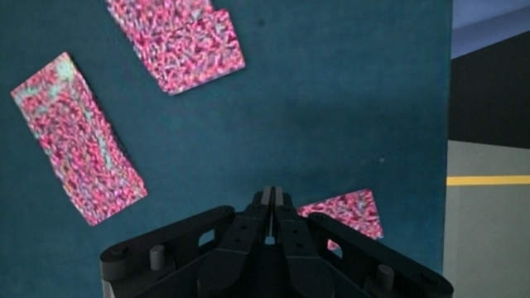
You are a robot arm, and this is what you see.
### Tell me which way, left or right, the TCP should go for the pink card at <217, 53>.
left

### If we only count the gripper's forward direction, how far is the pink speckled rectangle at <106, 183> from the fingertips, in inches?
~2.2 inches

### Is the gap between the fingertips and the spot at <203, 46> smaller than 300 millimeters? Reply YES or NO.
YES

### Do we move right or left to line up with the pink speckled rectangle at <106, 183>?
left

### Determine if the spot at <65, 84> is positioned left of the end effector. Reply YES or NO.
YES

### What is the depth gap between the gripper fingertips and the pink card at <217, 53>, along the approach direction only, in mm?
~53 millimeters

